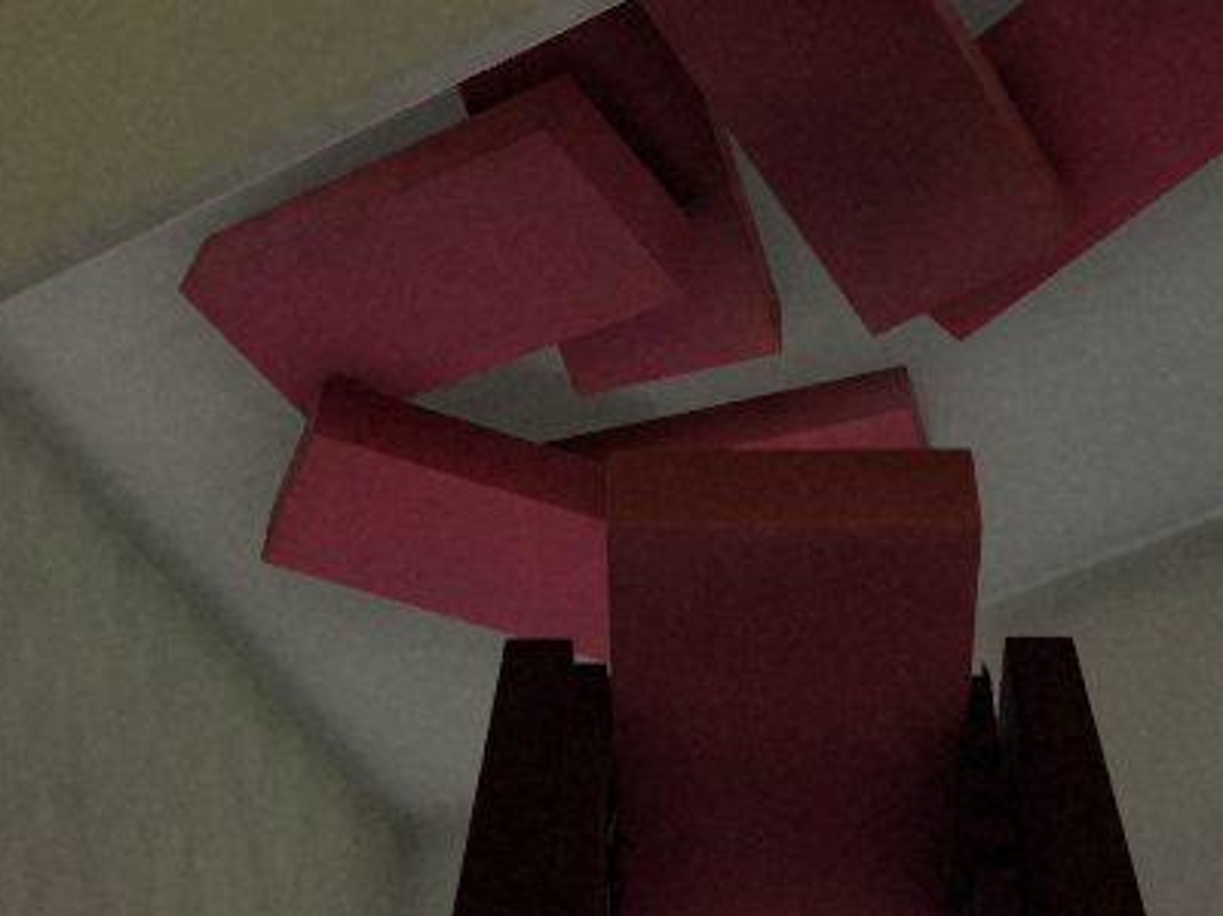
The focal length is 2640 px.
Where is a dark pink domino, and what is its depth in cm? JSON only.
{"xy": [905, 84], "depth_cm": 21.7}
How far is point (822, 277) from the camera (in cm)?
24.9
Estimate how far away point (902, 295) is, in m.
0.232
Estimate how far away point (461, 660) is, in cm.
28.3
